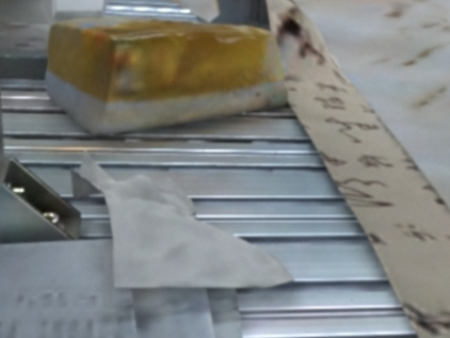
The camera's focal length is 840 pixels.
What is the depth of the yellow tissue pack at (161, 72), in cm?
52.5
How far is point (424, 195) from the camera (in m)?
0.443
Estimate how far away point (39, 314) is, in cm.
30.1
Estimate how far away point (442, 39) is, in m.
0.740
